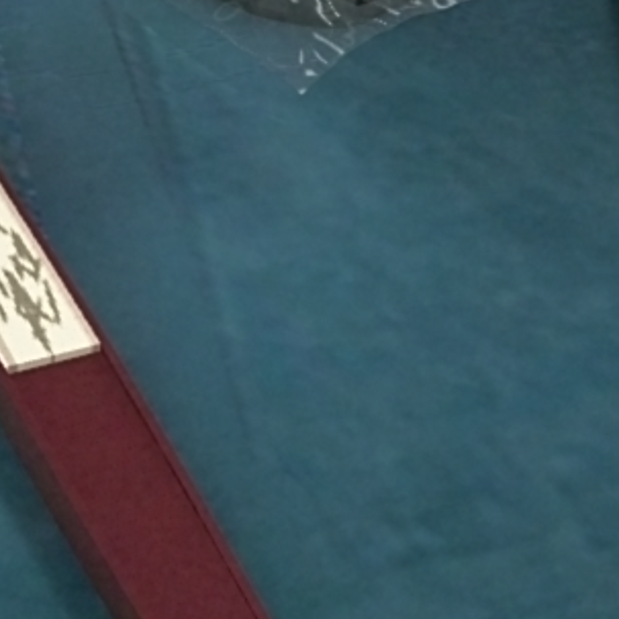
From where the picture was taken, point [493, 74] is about 59.3 centimeters away.
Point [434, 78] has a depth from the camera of 58.7 centimeters.
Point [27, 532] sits 40.0 centimeters from the camera.
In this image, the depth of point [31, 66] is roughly 57.6 centimeters.
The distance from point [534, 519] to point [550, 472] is 1.8 centimeters.
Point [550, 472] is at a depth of 42.7 centimeters.
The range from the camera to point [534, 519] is 41.3 centimeters.
